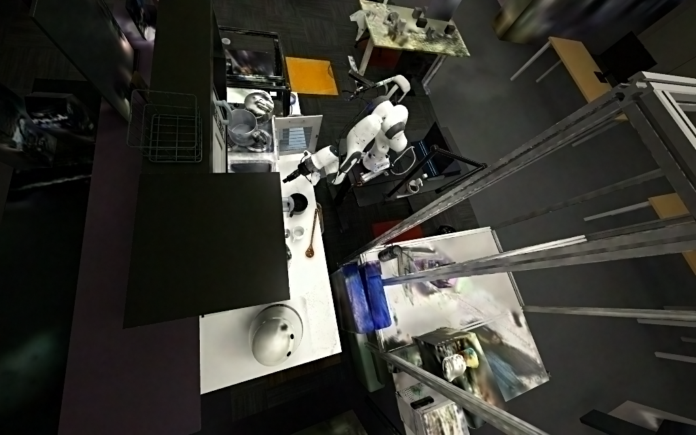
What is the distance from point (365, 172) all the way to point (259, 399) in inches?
78.37

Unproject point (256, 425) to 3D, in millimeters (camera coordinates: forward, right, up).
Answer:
(1757, -709, -1609)

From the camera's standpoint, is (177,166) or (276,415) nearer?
(177,166)

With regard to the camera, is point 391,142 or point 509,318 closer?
point 391,142

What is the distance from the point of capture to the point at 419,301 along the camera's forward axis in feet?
5.331

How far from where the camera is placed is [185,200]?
19.09 inches

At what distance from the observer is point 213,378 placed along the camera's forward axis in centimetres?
110.1

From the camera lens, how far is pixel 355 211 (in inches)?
100.91

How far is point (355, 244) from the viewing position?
7.998 ft

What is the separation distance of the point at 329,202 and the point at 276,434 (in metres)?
2.031

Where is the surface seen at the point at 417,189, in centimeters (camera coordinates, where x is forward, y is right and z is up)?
(186.1, 57.2, 22.6)

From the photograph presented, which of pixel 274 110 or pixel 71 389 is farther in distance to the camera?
pixel 274 110

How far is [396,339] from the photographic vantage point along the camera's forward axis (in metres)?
1.501

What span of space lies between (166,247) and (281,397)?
2.000m

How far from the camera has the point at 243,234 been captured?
494 millimetres

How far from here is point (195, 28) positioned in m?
0.635

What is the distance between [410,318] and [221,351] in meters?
1.154

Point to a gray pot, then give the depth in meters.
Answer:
[250, 135], 0.920 meters
